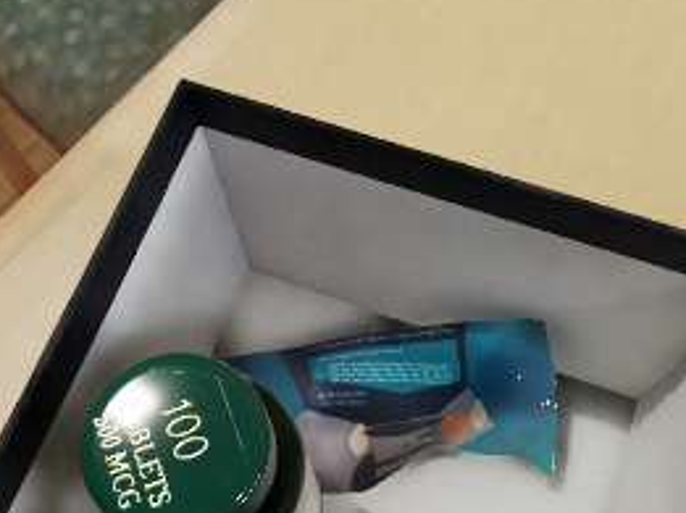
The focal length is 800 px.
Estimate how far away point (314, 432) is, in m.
0.269
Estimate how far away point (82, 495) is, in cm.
21.4
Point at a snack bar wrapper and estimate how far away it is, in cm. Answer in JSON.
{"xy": [482, 403], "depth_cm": 25.2}
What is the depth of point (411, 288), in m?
0.256
